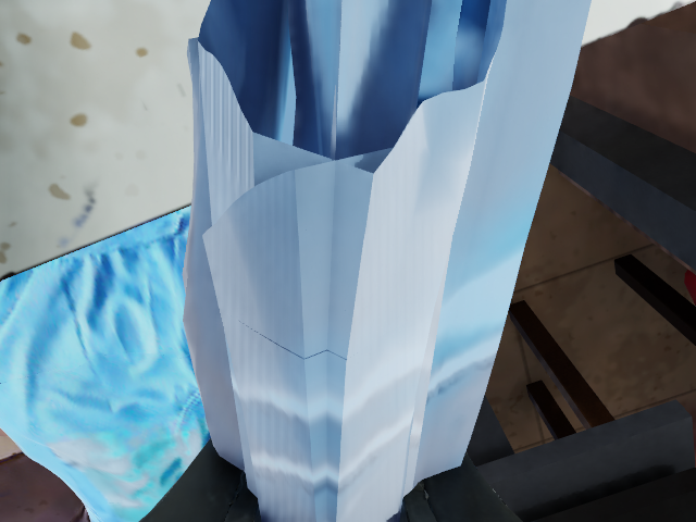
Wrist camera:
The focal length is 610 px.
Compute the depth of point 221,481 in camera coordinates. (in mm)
approx. 64 millimeters
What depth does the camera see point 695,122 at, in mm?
approx. 585 millimeters
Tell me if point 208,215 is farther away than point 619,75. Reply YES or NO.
NO
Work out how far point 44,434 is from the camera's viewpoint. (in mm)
approx. 561 millimeters
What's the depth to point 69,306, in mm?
approx. 509 millimeters
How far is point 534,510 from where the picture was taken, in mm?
approx. 296 millimeters
